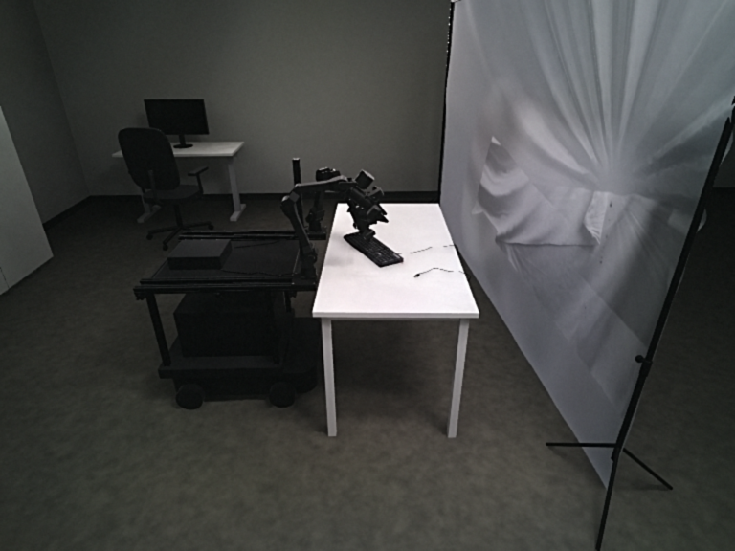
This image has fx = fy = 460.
Of the two, point (x=96, y=490) and point (x=380, y=394), which one is farther back? Answer in a sentence.
Point (x=380, y=394) is further.
Which is more close to camera, the black keyboard @ (x=376, y=246) or point (x=488, y=495)? Tell me briefly.
Point (x=488, y=495).
I'm wondering how far point (x=488, y=495) is from the black keyboard @ (x=376, y=246). No need to be exact. Tell me briefly.
130 cm or so.
